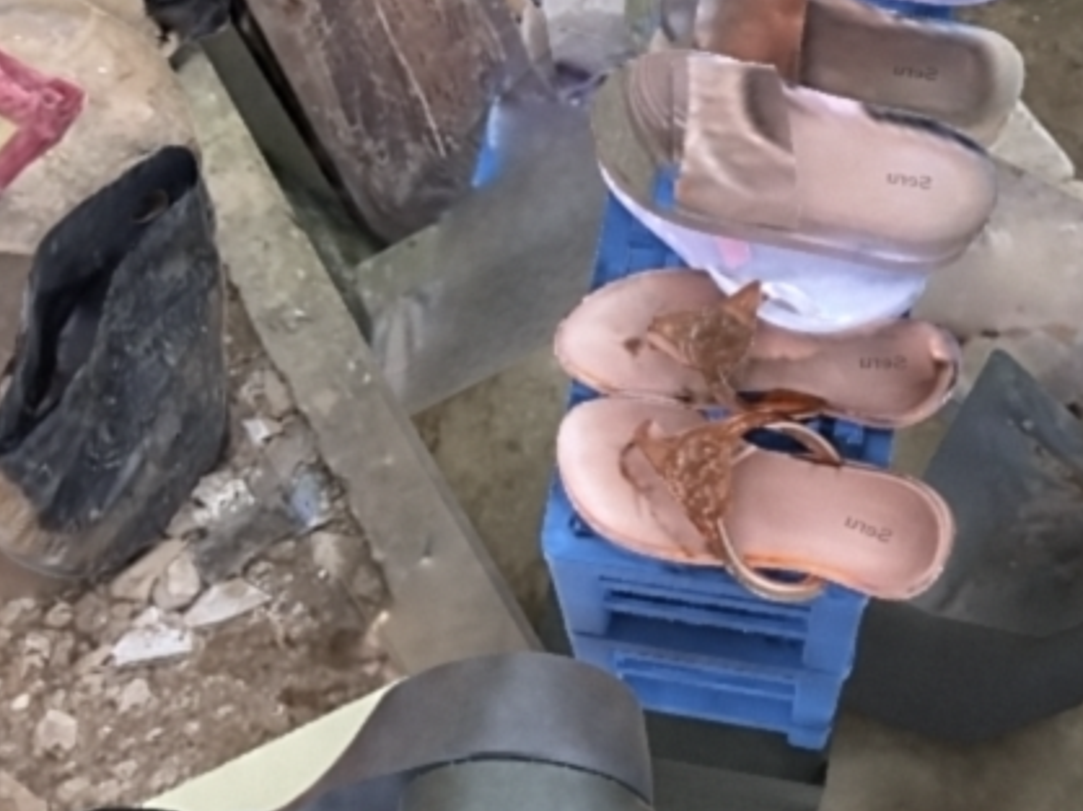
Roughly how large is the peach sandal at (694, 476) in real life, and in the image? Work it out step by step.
True size ≈ 19.4 cm
Edges: (559, 429), (942, 564)
Apparent size = √((942 - 559)² + (564 - 429)²) = 406 px
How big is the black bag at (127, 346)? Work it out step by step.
True size ≈ 31.0 cm
Edges: (54, 574), (191, 150)
Apparent size = √((191 - 54)² + (574 - 150)²) = 446 px
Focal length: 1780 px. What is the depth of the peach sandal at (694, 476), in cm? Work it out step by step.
Distance = focal length · true size / apparent size = 1780 · 19.4 / 406 = 85.1 cm
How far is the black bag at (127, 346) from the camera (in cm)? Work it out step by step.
Distance = focal length · true size / apparent size = 1780 · 31.0 / 446 = 123.7 cm
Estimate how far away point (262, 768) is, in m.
1.167
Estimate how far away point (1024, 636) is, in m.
1.194
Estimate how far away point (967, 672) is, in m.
1.309
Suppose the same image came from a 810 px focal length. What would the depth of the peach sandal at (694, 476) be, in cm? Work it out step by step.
Distance = focal length · true size / apparent size = 810 · 19.4 / 406 = 38.7 cm
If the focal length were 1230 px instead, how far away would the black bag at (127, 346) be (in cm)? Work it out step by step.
Distance = focal length · true size / apparent size = 1230 · 31.0 / 446 = 85.5 cm
